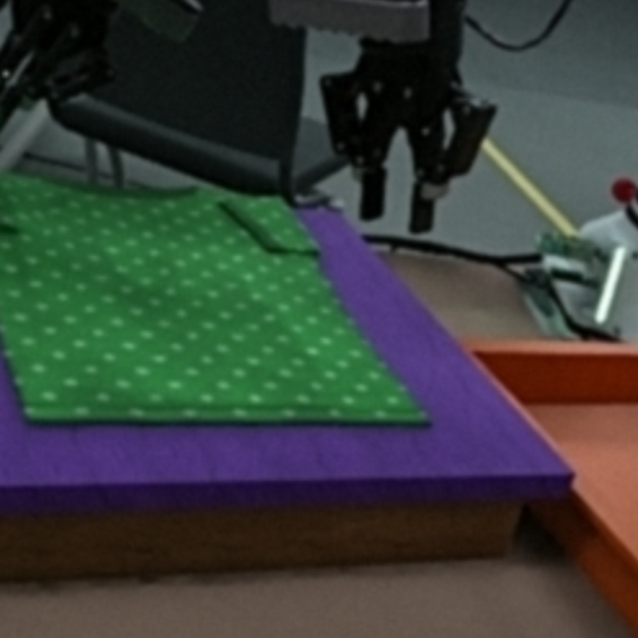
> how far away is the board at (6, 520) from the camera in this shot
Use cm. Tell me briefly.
I'd say 86.1 cm.
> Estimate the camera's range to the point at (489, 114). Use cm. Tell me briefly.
Roughly 96.8 cm.
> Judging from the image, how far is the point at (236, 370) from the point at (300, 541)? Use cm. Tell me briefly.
Somewhere around 13.4 cm.
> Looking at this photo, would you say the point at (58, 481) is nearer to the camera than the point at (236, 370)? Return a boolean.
true
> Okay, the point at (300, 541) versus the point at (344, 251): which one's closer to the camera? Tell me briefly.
The point at (300, 541) is closest.
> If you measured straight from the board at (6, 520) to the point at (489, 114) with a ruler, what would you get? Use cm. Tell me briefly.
Somewhere around 41.9 cm.
